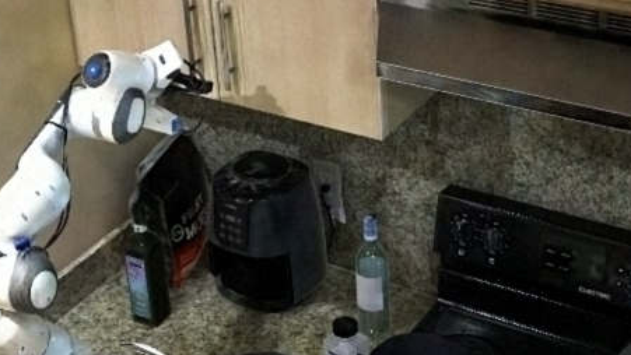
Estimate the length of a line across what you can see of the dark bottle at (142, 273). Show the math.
Real span ≈ 9.2 cm
Edge pixels: (127, 275), (166, 270)
Apparent span = √((166 − 127)² + (275 − 270)²) = 39 px
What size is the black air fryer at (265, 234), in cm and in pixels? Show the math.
Real span ≈ 38.9 cm
Edge pixels: (257, 149), (273, 312)
Apparent span = √((273 − 257)² + (312 − 149)²) = 164 px
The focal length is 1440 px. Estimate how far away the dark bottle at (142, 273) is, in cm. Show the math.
Depth = focal length × real span ÷ apparent span = 1440 × 9.2 ÷ 39 = 339.7 cm
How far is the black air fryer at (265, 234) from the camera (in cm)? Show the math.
Depth = focal length × real span ÷ apparent span = 1440 × 38.9 ÷ 164 = 341.6 cm
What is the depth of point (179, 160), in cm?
359.6
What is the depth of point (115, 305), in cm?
352.9
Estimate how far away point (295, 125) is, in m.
3.469
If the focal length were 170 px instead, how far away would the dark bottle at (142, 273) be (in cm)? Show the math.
Depth = focal length × real span ÷ apparent span = 170 × 9.2 ÷ 39 = 40.1 cm
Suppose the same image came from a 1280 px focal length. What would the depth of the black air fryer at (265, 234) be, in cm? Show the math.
Depth = focal length × real span ÷ apparent span = 1280 × 38.9 ÷ 164 = 303.6 cm
